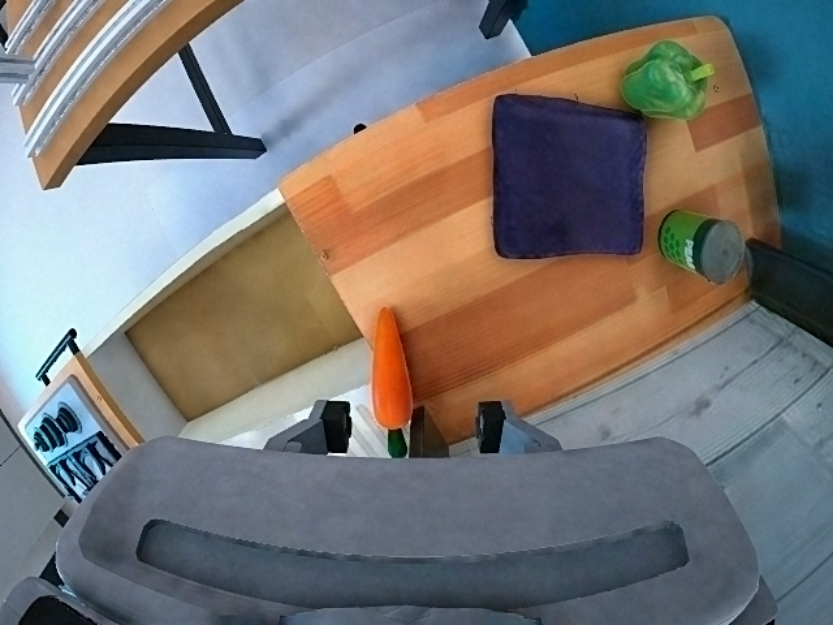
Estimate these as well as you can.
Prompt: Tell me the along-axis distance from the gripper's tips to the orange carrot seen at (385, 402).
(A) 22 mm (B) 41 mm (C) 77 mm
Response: C

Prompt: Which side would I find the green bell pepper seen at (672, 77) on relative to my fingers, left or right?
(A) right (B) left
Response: A

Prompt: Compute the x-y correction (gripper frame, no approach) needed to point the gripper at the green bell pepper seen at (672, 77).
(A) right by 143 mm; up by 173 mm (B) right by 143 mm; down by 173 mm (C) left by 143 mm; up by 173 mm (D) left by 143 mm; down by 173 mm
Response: A

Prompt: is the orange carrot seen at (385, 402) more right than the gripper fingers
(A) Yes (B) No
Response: B

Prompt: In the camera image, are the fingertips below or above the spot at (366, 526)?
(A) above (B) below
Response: A

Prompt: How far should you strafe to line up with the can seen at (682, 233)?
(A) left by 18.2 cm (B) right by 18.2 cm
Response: B

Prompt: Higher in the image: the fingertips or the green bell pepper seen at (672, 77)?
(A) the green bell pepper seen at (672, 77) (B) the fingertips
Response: A

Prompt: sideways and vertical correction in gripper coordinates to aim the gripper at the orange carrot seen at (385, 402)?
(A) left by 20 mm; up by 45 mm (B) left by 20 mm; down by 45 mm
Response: B

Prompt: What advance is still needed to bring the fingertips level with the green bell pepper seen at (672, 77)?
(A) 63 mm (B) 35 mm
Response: B

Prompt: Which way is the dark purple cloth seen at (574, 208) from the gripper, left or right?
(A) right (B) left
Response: A

